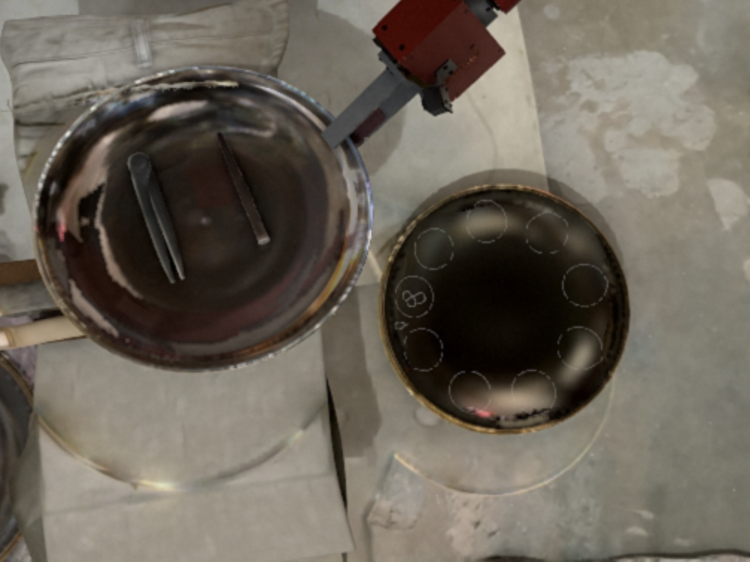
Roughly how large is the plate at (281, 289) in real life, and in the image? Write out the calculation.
Actual span ≈ 32.5 cm
Edge pixels: (31, 219), (372, 219)
Span in pixels = 372 - 31 = 341 px
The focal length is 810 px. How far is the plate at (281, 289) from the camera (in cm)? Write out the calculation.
Distance from the camera = focal length * actual span / span in pixels = 810 * 32.5 / 341 = 77.2 cm
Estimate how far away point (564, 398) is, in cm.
105.9
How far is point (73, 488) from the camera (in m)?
0.816
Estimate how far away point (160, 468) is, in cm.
82.2
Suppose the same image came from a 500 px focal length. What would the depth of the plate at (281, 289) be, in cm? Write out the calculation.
Distance from the camera = focal length * actual span / span in pixels = 500 * 32.5 / 341 = 47.7 cm
